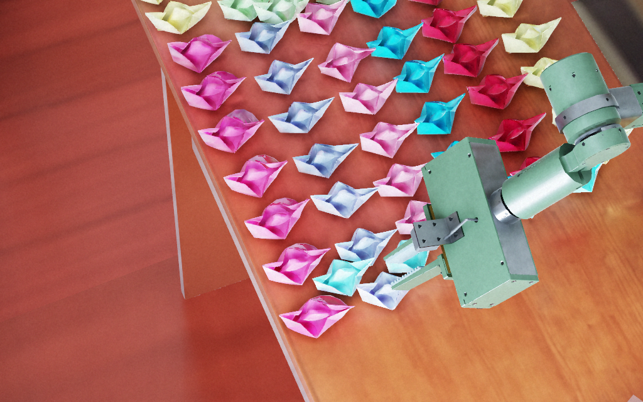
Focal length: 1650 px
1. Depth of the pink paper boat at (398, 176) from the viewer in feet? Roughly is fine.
approximately 6 feet
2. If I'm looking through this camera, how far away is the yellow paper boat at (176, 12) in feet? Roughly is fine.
approximately 6 feet
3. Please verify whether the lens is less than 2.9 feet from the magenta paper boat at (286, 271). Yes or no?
no
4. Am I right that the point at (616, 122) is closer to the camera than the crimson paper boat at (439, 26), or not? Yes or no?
yes
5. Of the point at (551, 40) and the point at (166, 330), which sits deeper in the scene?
the point at (166, 330)
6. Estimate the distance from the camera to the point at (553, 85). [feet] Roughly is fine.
approximately 5 feet
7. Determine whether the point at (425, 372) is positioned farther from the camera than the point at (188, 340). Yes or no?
no
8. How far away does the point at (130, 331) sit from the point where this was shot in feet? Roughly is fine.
approximately 8 feet
